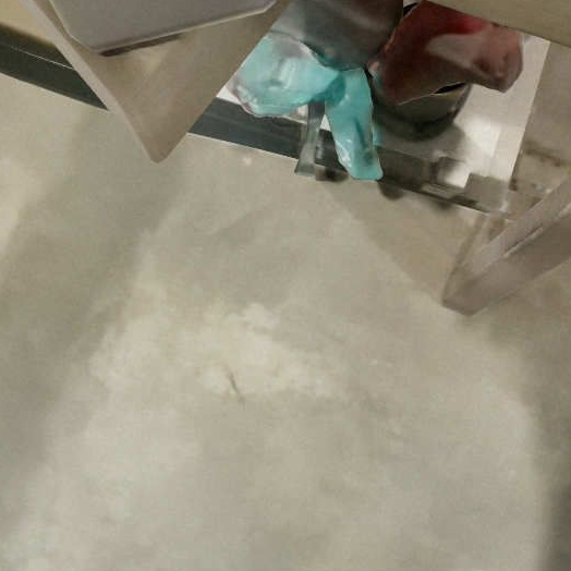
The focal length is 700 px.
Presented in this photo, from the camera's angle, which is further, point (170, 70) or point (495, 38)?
point (495, 38)

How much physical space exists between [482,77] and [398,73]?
101 millimetres

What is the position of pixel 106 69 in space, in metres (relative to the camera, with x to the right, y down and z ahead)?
(-0.061, -0.074, 0.236)

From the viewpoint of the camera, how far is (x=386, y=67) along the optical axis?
0.817 m

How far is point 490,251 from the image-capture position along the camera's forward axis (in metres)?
0.880

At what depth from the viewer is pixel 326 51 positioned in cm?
82.5

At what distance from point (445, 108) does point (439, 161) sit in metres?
0.072

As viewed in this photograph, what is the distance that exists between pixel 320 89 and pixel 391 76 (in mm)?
85

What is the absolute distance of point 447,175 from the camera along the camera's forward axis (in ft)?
3.160

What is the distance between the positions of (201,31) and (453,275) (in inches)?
34.73

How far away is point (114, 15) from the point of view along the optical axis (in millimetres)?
214

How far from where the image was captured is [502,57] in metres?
0.851

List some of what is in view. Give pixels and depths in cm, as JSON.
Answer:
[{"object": "turquoise plastic bag", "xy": [314, 77], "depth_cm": 82.2}]

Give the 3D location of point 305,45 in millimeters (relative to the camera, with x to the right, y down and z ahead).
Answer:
(24, -286, 830)

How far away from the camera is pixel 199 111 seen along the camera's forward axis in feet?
0.946

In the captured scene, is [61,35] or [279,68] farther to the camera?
[279,68]

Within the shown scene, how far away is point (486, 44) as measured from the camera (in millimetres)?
839
